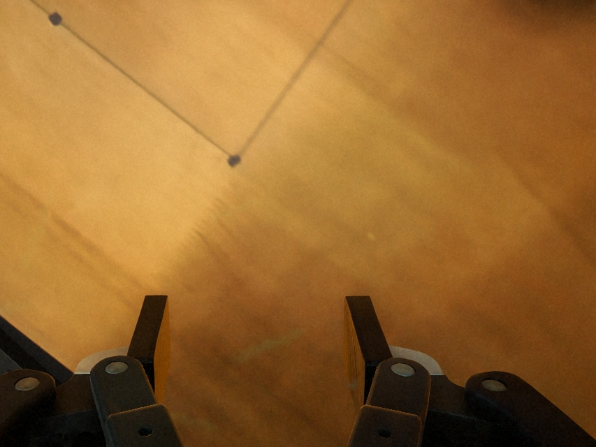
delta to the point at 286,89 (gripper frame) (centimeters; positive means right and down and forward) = [1.6, -5.2, 11.3]
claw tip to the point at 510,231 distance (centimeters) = 14.3
